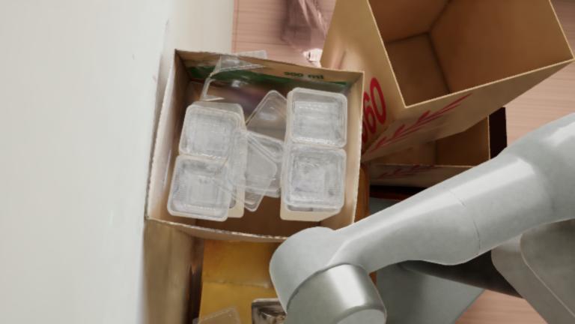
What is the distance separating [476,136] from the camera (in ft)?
3.776

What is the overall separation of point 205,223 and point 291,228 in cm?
21.0

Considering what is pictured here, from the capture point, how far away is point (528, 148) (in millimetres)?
458

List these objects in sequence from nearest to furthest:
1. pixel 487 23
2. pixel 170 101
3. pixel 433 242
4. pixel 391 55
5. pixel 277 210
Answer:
pixel 433 242 < pixel 170 101 < pixel 487 23 < pixel 277 210 < pixel 391 55

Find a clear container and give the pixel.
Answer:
[246,174]

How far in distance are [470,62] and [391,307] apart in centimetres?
90.2

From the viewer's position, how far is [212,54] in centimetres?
69.1

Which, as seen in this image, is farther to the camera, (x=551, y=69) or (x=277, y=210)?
(x=277, y=210)

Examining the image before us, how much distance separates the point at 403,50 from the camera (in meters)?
1.113

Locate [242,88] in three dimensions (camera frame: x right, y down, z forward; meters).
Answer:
(-0.087, -0.142, 0.816)

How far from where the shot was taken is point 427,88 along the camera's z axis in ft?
3.599

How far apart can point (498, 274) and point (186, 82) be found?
71.8 cm

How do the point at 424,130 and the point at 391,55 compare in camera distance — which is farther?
the point at 391,55

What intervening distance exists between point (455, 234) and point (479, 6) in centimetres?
66.7

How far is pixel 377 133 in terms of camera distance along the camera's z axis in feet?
2.699

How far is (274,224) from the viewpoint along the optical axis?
1023 millimetres

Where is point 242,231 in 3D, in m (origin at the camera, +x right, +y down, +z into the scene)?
(-0.108, 0.168, 1.017)

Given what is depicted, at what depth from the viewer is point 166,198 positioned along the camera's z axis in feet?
2.411

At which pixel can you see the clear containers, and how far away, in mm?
(308, 166), 732 mm
